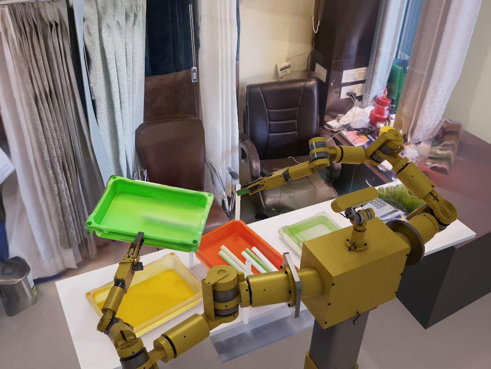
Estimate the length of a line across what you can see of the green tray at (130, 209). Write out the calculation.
Real size ≈ 44.3 cm
Edges: (96, 204), (205, 224)
Apparent size = √((205 − 96)² + (224 − 204)²) = 111 px
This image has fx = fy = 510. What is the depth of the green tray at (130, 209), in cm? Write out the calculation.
Distance = focal length × real size ÷ apparent size = 510 × 44.3 ÷ 111 = 203.5 cm
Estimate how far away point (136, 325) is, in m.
2.176
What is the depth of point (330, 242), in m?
1.689
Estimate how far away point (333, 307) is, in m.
1.667
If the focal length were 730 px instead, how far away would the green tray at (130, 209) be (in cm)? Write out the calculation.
Distance = focal length × real size ÷ apparent size = 730 × 44.3 ÷ 111 = 291.3 cm
